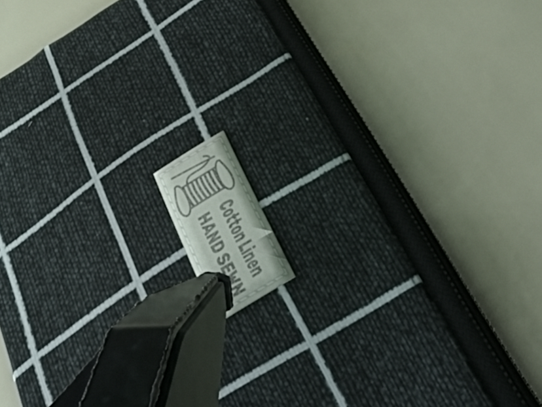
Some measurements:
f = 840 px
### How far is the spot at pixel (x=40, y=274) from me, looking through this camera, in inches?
Approximately 10.0 in.

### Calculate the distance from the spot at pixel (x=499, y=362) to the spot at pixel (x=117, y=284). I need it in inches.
Straight line: 4.2 in.

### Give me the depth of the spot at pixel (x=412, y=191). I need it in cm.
23.2 cm or so.

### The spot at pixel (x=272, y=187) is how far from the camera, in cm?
Looks like 22.8 cm.

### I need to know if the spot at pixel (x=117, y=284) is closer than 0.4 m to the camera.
Yes.

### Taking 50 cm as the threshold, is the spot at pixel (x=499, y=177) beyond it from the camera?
No.

